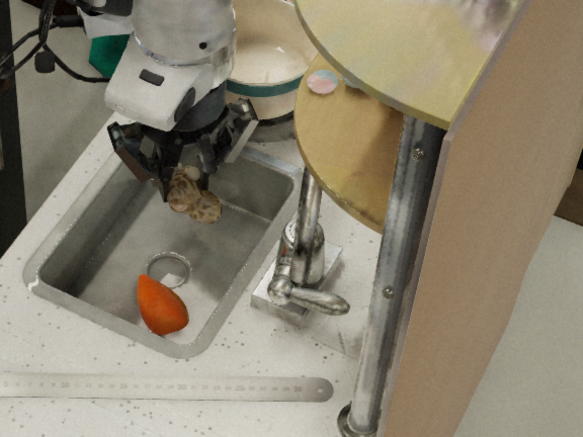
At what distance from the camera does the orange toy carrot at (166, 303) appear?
Along the camera's viewing axis, the orange toy carrot at (166, 303) is 1.47 m out.
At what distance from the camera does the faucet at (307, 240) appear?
Along the camera's viewing axis, the faucet at (307, 240) is 1.26 m out.
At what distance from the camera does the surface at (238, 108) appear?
Along the camera's viewing axis, the surface at (238, 108) is 1.44 m out.
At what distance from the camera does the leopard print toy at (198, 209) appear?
Along the camera's viewing axis, the leopard print toy at (198, 209) is 1.49 m out.
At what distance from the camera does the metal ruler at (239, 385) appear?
Along the camera's viewing axis, the metal ruler at (239, 385) is 1.36 m out.
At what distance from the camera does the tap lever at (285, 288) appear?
Along the camera's viewing axis, the tap lever at (285, 288) is 1.37 m out.
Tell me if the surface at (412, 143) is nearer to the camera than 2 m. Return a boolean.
True
